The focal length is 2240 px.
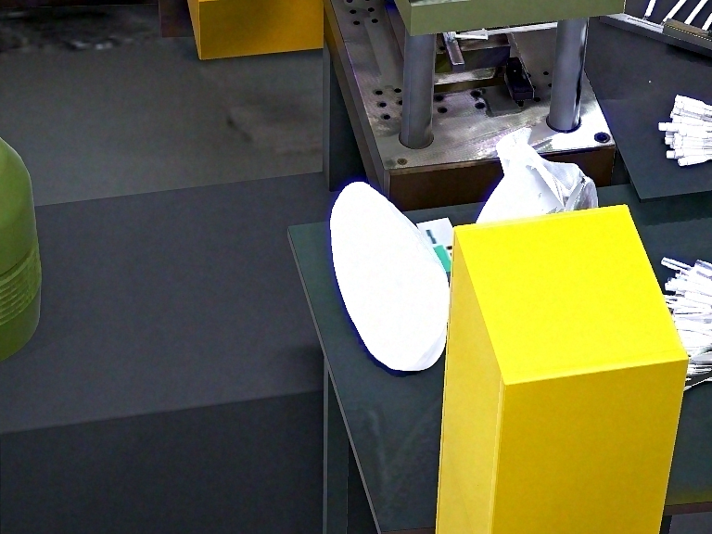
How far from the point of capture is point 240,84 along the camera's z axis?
14.840 feet

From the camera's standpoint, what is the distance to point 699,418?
269.4cm

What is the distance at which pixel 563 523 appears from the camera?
1.982 m

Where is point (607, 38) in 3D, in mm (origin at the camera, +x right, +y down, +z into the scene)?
(350, -317, 3118)

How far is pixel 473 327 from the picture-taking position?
1.936 meters

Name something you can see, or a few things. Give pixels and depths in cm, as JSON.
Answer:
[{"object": "metal bar", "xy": [680, 32], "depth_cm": 302.8}, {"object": "yellow machine", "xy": [545, 439], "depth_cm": 189.4}, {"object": "white sack", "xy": [372, 264], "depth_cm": 278.6}]

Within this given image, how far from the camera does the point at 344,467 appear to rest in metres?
3.176

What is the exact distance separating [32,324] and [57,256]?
16.8 cm

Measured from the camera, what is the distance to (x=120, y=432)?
316.0cm

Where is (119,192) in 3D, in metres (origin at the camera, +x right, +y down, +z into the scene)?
(-0.452, -0.143, 4.287)

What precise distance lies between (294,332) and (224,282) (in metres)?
0.147

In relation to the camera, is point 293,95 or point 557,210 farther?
point 293,95

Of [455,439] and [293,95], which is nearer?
[455,439]

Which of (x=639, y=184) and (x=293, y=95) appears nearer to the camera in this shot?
(x=639, y=184)

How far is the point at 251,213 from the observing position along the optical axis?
3439 millimetres

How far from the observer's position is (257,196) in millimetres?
3468

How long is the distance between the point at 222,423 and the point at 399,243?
527mm

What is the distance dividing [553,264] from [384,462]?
75.5 centimetres
